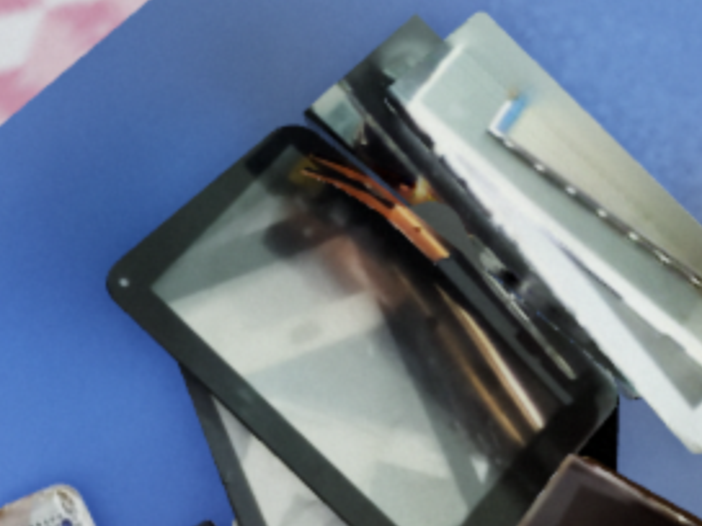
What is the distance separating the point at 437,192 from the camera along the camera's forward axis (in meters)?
0.585

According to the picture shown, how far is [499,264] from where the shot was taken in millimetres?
580

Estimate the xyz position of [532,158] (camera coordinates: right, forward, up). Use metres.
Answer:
(0.079, 0.578, 0.045)

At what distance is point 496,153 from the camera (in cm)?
57.9

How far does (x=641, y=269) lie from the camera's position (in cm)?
57.0

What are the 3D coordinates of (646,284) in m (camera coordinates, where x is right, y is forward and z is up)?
(0.127, 0.569, -0.009)

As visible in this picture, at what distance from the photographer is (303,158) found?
0.581 meters

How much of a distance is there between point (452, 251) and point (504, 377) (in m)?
0.058

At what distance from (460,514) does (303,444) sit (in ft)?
0.235

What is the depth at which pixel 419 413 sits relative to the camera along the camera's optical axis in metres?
0.566

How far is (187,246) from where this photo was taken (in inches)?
22.75

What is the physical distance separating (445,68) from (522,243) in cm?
8.3

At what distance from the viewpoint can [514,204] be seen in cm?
57.5

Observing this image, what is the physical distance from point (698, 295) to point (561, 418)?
0.261 ft
